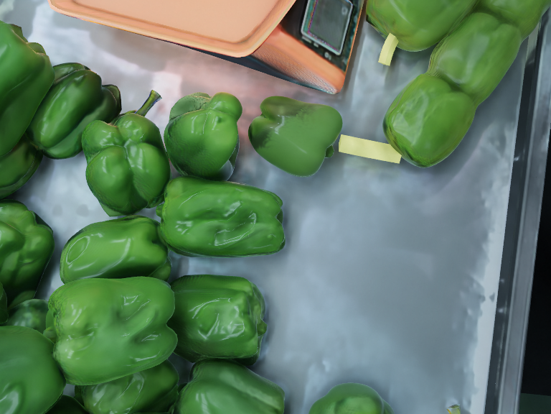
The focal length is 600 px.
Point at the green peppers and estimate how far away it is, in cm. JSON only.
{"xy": [430, 116], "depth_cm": 55.9}
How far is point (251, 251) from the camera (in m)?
0.564
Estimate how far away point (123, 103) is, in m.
0.625
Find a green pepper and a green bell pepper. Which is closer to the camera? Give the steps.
Green pepper: at (107, 325), depth: about 47.2 cm
Green bell pepper: at (299, 136), depth: about 54.6 cm
Depths: 47.2 < 54.6
Answer: green pepper
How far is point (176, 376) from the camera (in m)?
0.555
